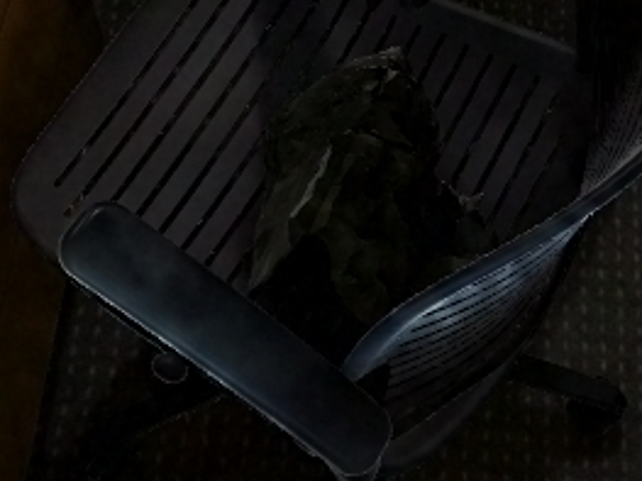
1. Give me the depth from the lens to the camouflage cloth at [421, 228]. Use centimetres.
Approx. 106.2 centimeters
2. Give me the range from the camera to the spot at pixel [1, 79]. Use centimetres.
Approx. 117.4 centimeters
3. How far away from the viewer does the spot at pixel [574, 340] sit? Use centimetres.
Approx. 150.5 centimeters
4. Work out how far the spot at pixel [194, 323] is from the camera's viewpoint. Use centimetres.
Approx. 70.0 centimeters
